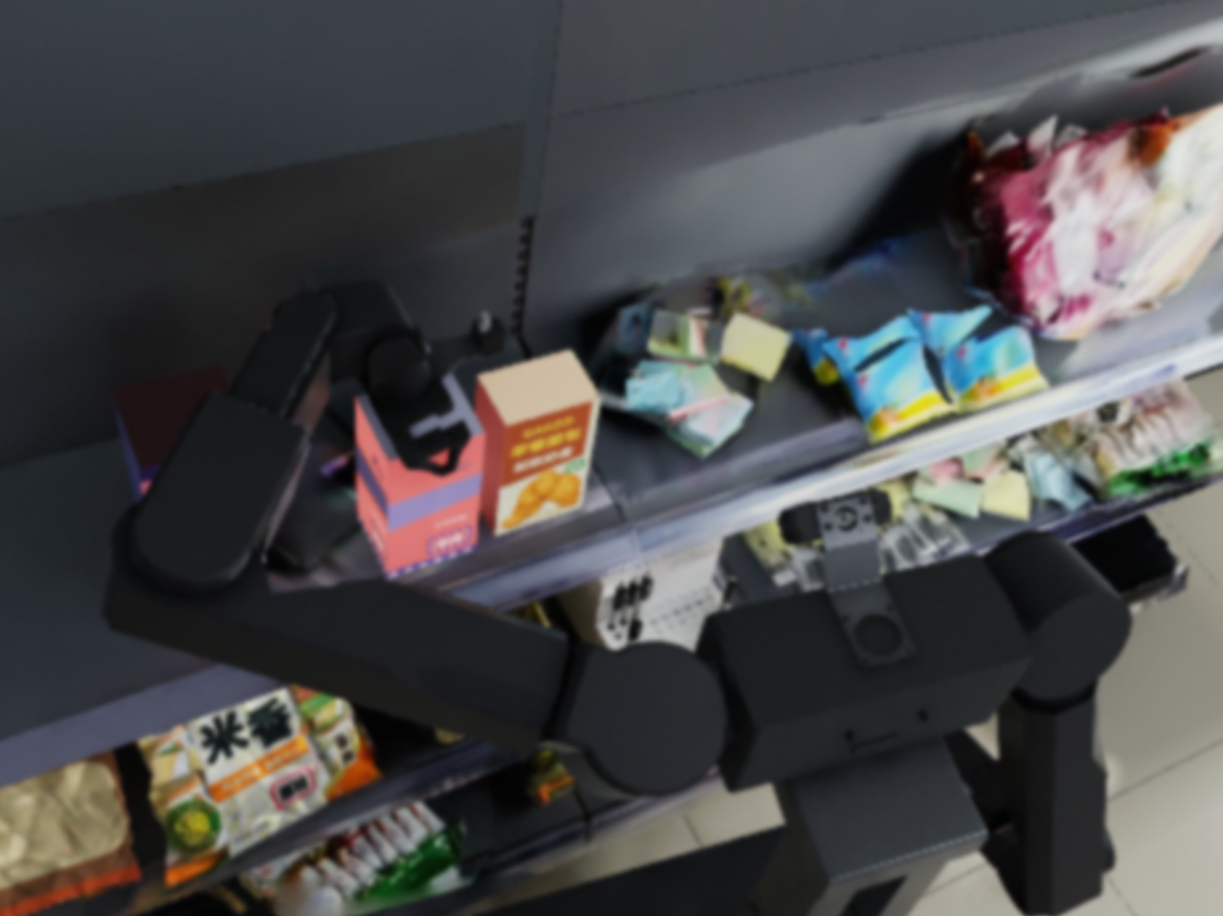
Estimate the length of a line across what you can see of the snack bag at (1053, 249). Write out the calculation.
True size ≈ 28.2 cm
Edge pixels: (1029, 133), (1073, 339)
Apparent size = sqrt((1073 - 1029)^2 + (339 - 133)^2) = 211 px
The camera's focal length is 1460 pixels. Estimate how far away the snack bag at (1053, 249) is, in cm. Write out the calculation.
Distance = focal length * true size / apparent size = 1460 * 28.2 / 211 = 195.1 cm
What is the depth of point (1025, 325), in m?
1.959
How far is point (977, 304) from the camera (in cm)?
198.3
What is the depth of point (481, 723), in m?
1.112
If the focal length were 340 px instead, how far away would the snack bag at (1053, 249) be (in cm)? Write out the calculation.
Distance = focal length * true size / apparent size = 340 * 28.2 / 211 = 45.4 cm
